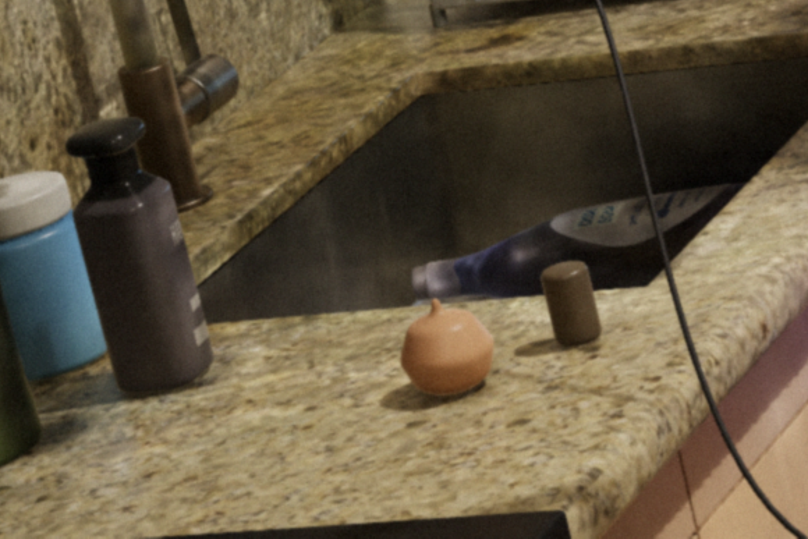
1. How wide must the gripper open to fit around the dark soap bottle at (169, 327)? (Unit: meters) Leave out the unit.
0.06
2. Depth to the dark soap bottle at (169, 327), please. (Unit: meters) Leave out the unit.
3.41
3. Please estimate the real-world length of the dark soap bottle at (169, 327), taking its longest visible dimension. (Unit: meters) Leave out the unit.
0.18
